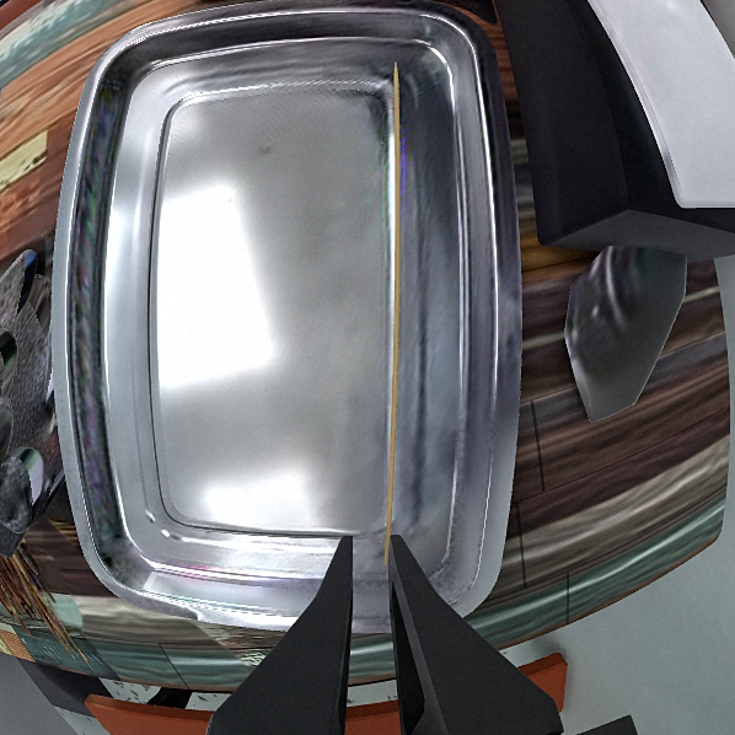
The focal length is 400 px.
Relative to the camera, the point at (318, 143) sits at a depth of 15.4 cm.
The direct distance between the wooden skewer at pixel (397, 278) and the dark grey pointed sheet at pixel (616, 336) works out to 10.2 cm.
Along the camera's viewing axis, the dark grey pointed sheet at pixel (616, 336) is 15.3 cm out.
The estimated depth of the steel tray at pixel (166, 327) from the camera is 15.9 cm.
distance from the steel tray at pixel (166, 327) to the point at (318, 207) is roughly 8.5 cm
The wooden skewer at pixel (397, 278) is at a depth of 16.0 cm.
